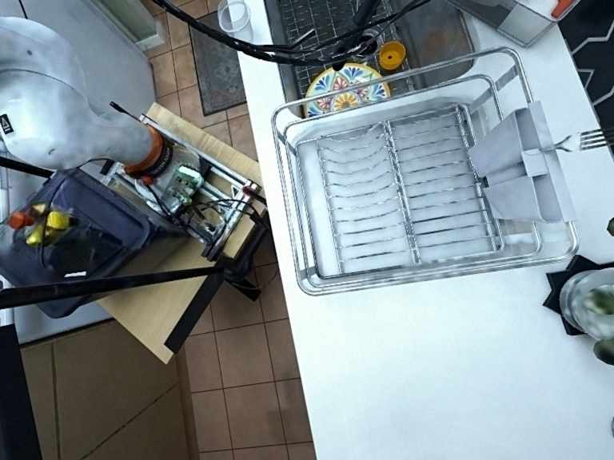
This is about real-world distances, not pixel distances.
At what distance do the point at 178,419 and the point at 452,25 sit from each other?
2026 mm

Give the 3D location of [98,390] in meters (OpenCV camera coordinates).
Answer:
(-0.873, 0.675, 0.933)

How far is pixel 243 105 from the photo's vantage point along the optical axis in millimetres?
1548

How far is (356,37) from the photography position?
11.76 inches

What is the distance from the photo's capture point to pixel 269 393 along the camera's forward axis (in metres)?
1.340

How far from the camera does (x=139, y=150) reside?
51.9cm

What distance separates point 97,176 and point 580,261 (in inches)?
66.52

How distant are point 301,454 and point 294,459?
0.167 ft

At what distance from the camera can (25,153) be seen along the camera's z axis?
345mm

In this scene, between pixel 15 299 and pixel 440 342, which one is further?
pixel 440 342

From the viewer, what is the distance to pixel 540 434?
1.238 feet

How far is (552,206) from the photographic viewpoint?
29.9cm

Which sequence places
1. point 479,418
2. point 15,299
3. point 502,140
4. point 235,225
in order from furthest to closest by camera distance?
point 235,225, point 479,418, point 502,140, point 15,299

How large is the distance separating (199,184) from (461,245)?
70.3cm

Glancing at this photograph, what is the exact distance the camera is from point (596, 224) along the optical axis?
392mm

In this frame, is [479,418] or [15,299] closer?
[15,299]

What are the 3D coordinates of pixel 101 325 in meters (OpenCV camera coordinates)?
(-0.936, 0.436, 1.016)
